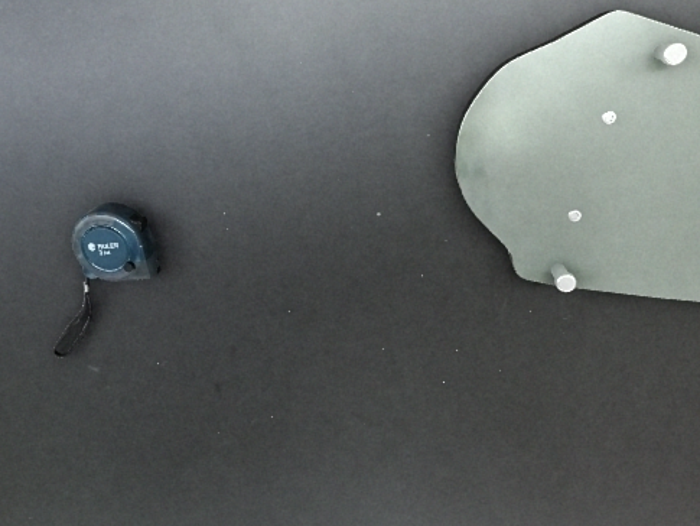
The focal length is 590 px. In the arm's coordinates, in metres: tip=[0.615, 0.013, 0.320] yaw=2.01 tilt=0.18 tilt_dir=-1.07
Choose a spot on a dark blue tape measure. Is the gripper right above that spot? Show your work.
Dark blue tape measure: pixel (110, 243)
Spot straight below the gripper: (390, 100)
Offset right in the picture ≈ -0.212 m
Offset up in the picture ≈ -0.112 m
Picture right, in the arm's axes = (cos(yaw), sin(yaw)) = (cos(2.01), sin(2.01)) = (-0.425, 0.905)
Picture up, in the arm's axes = (-sin(yaw), cos(yaw)) = (-0.905, -0.425)
Move = offset right × picture right + offset up × picture up = -0.212 × (-0.425, 0.905) + (-0.112) × (-0.905, -0.425) = (0.191, -0.144) m
New position = tip + move = (0.615, 0.013) + (0.191, -0.144) = (0.806, -0.131) m
Length of the move = √(0.191² + (-0.144)²) = 0.239 m
Lined up (within 0.02 m)? 0.239 ≥ 0.02, so no
